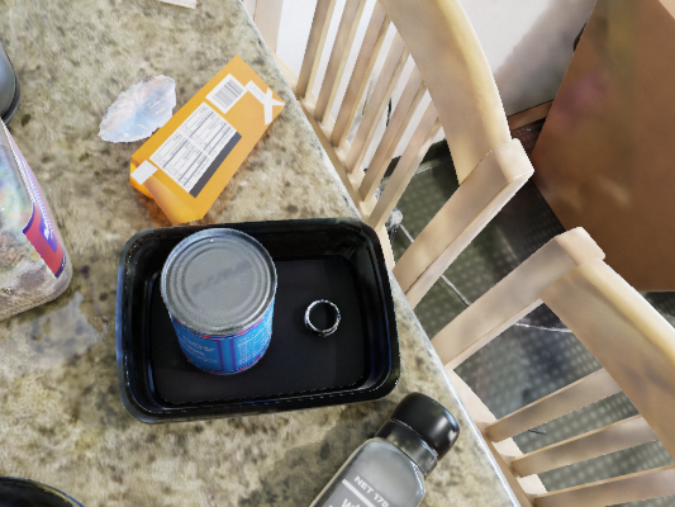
Question: What distance separates the clear jar located at [5, 238] from the camera? No need to be exact. Tell me briefly.
Answer: Roughly 16in from the viewpoint.

Question: How far does the camera sit from the wooden chair located at [421, 34]? No need to be exact. Answer in a sentence.
Answer: The depth is 25in.

Question: Does the blue container located at [231, 337] appear closer to the camera than point [179, 84] in this picture?
Answer: Yes

Question: distance the orange packet located at [172, 174] and the wooden chair located at [421, 34]
No need to be exact. Answer in a sentence.
Answer: They're about 11in apart.

Question: In the actual world, the clear jar located at [5, 238] is how far from point [41, 113]? No need to be exact. Tell me briefly.
Answer: Straight line: 9in.

Question: distance from the blue container located at [231, 337] to point [573, 171]? No need to be exact. Answer in a sentence.
Answer: The distance is about 54in.

Question: distance camera point [460, 327]
No need to be exact. Tell me briefly.
Answer: About 26in from the camera.

